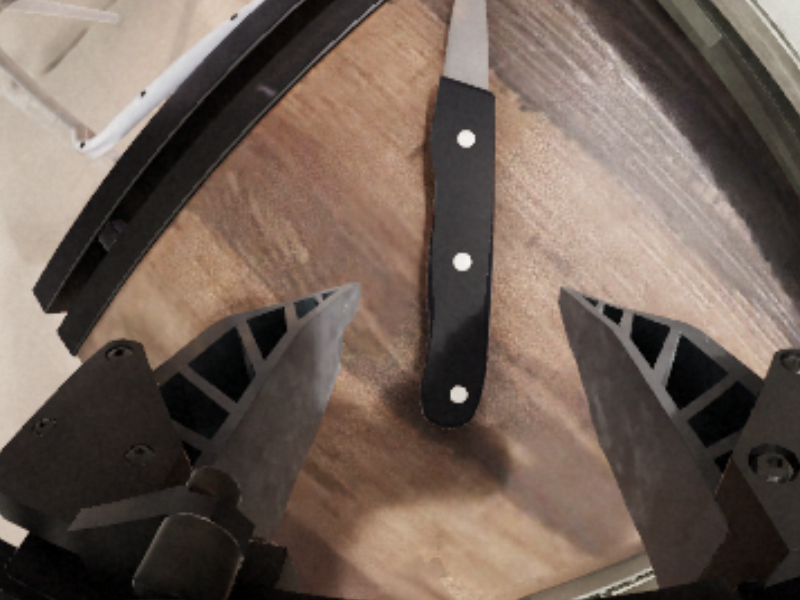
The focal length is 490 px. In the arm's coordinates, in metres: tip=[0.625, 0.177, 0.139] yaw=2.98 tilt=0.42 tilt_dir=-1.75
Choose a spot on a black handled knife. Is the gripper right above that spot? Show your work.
Black handled knife: pixel (469, 130)
Where the gripper would land: (459, 287)
Gap right in the picture: about 0.003 m
Gap up in the picture: about 0.052 m
Picture right, in the arm's axes = (cos(yaw), sin(yaw)) = (cos(2.98), sin(2.98)) = (-0.987, 0.161)
Picture up, in the arm's axes = (-sin(yaw), cos(yaw)) = (-0.161, -0.987)
Move = gap right * picture right + gap up * picture up = 0.003 * (-0.987, 0.161) + 0.052 * (-0.161, -0.987) = (-0.011, -0.051) m
Target = tip + move = (0.625, 0.177) + (-0.011, -0.051) = (0.614, 0.126) m
Length of the move = sqrt((-0.011)^2 + (-0.051)^2) = 0.052 m
Lined up (within 0.02 m)? 0.052 >= 0.02, so no
